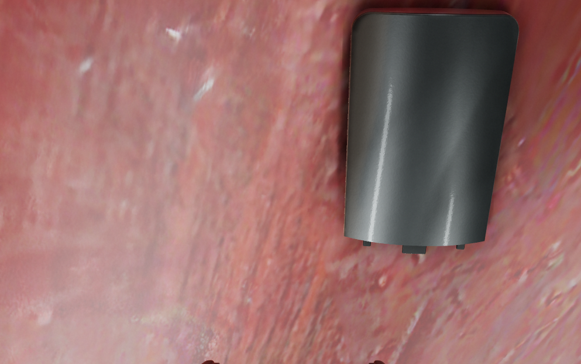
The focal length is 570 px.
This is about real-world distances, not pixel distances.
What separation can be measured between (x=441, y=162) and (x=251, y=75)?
0.049 meters

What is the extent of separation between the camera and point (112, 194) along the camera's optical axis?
15.3 centimetres

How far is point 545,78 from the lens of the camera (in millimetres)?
130

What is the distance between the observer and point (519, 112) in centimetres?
13.3

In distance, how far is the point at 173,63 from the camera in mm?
136

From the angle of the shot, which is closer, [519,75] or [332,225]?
[519,75]

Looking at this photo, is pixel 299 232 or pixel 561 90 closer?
pixel 561 90

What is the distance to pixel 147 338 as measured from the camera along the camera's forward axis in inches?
6.85

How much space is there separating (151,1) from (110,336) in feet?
0.331

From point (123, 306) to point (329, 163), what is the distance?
0.077m

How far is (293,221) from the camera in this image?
5.98 inches

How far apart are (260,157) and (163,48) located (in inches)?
1.35

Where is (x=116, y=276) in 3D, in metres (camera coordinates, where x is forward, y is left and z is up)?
(0.165, 0.050, -0.027)

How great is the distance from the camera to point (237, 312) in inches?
6.56

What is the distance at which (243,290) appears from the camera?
16.3 cm

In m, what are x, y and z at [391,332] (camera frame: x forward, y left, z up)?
(0.165, -0.030, -0.044)

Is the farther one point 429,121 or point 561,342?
point 561,342
